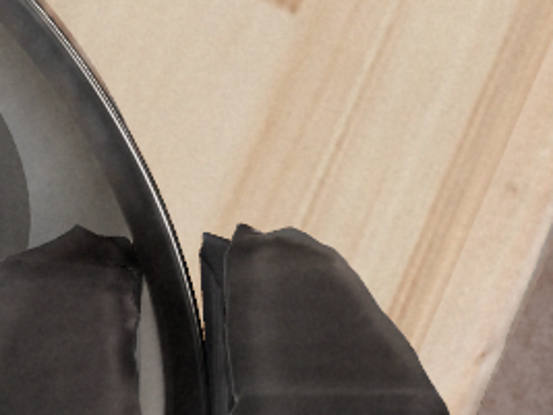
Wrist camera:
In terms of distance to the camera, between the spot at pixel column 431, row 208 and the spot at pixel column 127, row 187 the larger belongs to the spot at pixel column 431, row 208.
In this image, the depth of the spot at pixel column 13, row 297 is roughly 13.8 cm.
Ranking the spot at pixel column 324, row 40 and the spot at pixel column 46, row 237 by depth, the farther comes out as the spot at pixel column 324, row 40.
